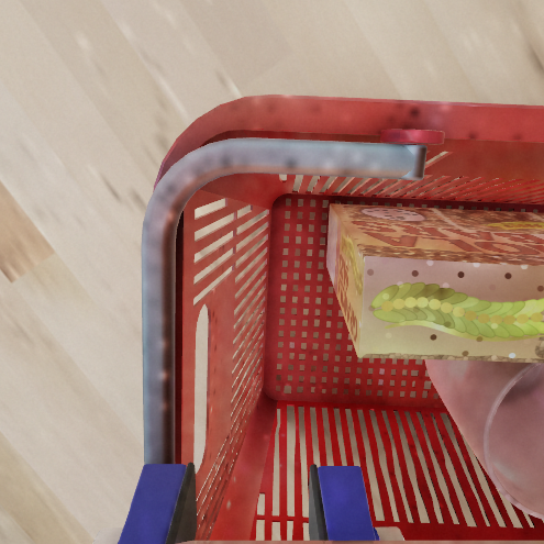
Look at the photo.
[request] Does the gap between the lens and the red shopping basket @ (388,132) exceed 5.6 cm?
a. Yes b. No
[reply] a
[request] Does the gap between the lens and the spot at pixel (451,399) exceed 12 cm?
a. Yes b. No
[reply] a
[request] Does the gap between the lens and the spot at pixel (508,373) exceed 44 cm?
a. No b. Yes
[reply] a
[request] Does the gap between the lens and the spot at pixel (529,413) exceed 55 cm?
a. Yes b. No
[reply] b
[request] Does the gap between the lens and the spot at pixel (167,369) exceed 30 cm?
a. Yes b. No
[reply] b
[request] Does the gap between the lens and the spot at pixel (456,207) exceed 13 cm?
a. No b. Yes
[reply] b
